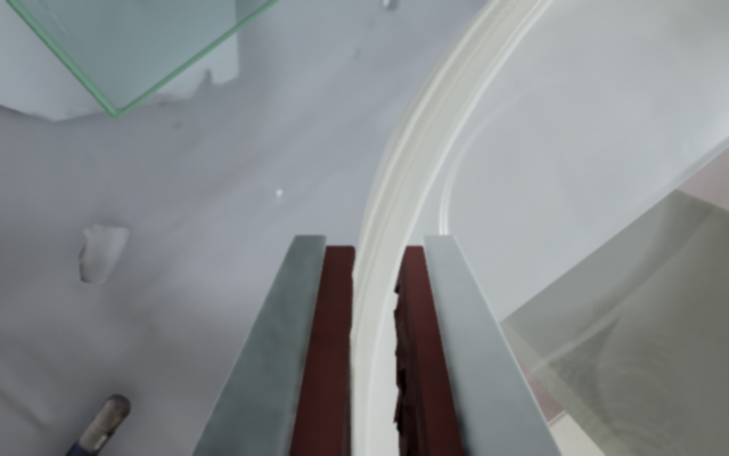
Work out which of the small white scrap at (93, 267) and pixel (340, 317) is closer to the camera. Answer in a sentence. Of the small white scrap at (93, 267) and pixel (340, 317), nearest the camera position is pixel (340, 317).
Nearer to camera: pixel (240, 454), or pixel (90, 424)? Answer in a sentence. Comparing how far pixel (240, 454) and pixel (90, 424) are from the camera, the nearer is pixel (240, 454).
Pixel (340, 317) and the small white scrap at (93, 267): distance? Answer in a sentence. In the real scene, pixel (340, 317) and the small white scrap at (93, 267) are separated by 0.123 m, point to point.
Compute the depth of pixel (106, 438) in camera coordinates. Tell me briefly. The camera is separated from pixel (106, 438) by 0.175 m.
Distance of pixel (286, 283) from the lens? Tell me briefly. The camera sees pixel (286, 283) at a depth of 0.060 m.
